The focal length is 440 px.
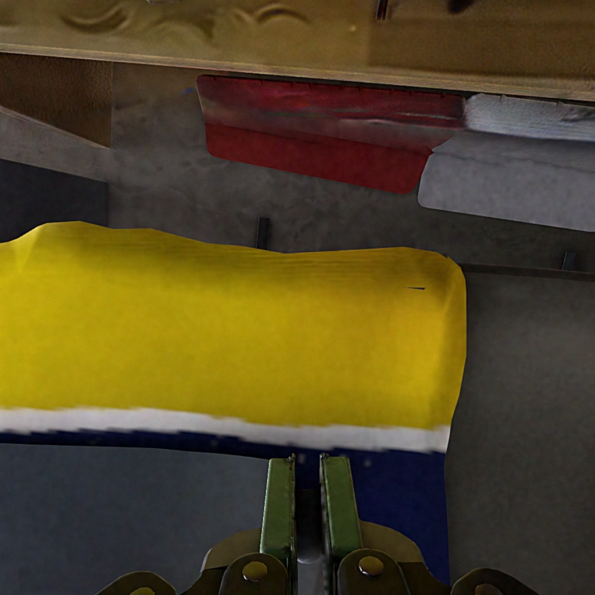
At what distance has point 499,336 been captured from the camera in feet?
0.433

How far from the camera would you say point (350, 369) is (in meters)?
0.133

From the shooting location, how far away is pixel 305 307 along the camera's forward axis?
0.130m

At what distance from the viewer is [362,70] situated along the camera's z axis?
421 millimetres

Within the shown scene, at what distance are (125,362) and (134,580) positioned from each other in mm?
69

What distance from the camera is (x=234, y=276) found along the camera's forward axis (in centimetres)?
12.9

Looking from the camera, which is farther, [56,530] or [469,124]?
[469,124]

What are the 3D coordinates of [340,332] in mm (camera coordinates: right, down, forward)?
(13, 10, 132)

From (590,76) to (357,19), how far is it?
0.760ft

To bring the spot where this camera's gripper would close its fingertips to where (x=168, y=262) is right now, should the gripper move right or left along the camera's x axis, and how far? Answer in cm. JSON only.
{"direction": "left", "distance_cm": 4.1}

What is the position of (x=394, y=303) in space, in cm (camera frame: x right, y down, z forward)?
(2.9, 0.2, 13.0)

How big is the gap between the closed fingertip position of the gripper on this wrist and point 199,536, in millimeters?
37

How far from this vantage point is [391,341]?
13.2cm

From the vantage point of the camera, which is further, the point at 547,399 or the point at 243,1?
the point at 243,1

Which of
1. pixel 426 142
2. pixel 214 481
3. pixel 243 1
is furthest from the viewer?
pixel 426 142

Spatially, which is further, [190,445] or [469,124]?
[469,124]

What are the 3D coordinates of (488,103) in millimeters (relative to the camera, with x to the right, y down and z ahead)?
(234, -236, 533)

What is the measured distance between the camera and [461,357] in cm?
13.1

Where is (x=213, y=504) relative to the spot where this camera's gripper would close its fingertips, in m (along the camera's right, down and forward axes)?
(-0.028, 0.006, 0.006)

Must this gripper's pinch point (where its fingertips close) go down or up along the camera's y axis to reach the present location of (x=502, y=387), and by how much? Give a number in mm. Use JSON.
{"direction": "up", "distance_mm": 27}

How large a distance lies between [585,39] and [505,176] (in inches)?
18.15

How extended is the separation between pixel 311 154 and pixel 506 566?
798 mm

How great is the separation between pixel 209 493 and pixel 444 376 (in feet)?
0.258

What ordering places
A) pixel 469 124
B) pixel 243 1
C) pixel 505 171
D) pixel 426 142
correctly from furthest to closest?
pixel 505 171
pixel 426 142
pixel 469 124
pixel 243 1

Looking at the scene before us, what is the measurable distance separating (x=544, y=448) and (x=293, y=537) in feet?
0.303

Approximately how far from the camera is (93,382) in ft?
0.441

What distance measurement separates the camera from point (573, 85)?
1.386ft
